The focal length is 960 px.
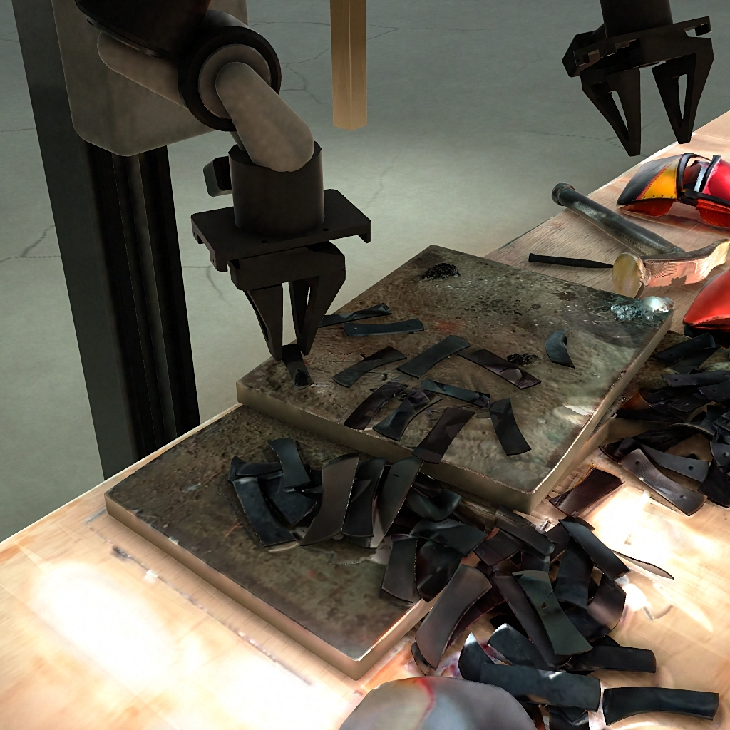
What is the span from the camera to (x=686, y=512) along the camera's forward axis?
1.991ft

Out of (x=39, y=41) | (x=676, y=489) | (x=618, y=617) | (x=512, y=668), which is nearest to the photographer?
(x=512, y=668)

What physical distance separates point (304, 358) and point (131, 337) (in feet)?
1.513

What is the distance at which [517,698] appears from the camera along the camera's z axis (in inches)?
18.90

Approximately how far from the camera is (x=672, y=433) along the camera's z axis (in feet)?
2.165

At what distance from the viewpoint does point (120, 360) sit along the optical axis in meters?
1.128

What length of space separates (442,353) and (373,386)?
0.064 m

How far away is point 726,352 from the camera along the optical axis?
740mm

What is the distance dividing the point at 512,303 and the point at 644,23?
0.271m

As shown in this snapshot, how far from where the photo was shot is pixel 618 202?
100.3cm

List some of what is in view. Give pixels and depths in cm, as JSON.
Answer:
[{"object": "dark strap", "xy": [562, 634], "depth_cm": 50.4}, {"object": "punched strap", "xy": [681, 502], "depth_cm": 61.4}]

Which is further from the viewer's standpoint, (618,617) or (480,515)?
(480,515)

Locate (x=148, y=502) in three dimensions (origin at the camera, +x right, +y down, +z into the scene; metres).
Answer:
(-0.134, 0.085, 0.597)

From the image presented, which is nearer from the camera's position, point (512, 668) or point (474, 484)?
point (512, 668)

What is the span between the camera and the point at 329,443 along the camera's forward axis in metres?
0.646

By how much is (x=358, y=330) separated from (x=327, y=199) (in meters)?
0.130

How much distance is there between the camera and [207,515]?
0.586 metres

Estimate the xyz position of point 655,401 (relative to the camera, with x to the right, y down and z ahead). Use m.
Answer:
(0.206, 0.026, 0.680)
